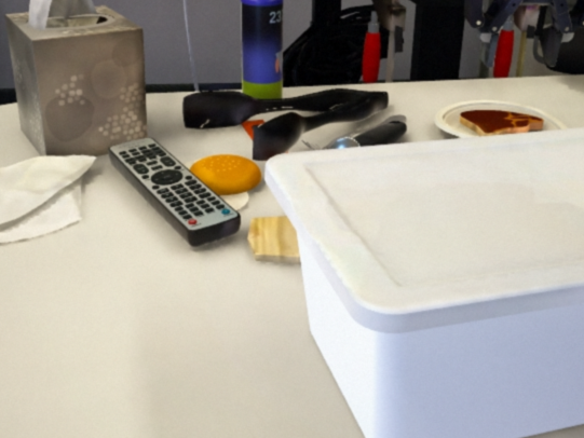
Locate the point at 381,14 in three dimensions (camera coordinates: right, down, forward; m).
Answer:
(0.124, -0.283, 1.041)

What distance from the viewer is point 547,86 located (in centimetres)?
105.4

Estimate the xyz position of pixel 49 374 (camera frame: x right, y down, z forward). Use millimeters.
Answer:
(-157, 101, 494)

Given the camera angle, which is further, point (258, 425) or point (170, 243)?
point (170, 243)

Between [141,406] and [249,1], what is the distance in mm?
555

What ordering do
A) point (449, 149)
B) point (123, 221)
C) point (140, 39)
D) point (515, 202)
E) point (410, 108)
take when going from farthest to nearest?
point (410, 108)
point (140, 39)
point (123, 221)
point (449, 149)
point (515, 202)

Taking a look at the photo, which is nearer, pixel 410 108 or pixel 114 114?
pixel 114 114

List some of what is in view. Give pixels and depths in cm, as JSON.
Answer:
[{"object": "grey tissue box", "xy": [104, 78], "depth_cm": 77.4}, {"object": "grey remote control", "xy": [199, 203], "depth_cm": 66.2}, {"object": "blue spray bottle", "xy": [266, 55], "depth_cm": 90.7}]

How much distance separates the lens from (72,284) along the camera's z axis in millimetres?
589

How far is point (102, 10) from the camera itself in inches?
32.91

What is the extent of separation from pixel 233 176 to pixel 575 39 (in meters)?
1.896

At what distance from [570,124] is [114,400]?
2.217ft

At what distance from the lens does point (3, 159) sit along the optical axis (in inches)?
31.41

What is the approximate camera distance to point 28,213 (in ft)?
2.254

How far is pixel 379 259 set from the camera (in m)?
0.387

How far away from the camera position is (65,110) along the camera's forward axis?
2.517ft

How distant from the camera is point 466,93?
3.350ft

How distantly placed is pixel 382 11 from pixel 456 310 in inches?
29.99
